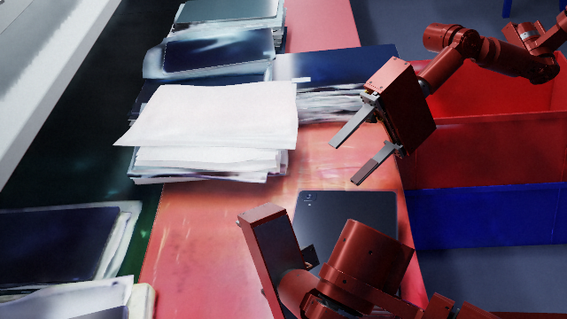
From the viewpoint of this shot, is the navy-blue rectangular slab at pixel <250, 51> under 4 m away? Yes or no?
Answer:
yes
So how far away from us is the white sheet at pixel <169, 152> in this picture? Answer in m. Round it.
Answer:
1.2 m
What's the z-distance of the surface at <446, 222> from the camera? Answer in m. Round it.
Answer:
2.1 m
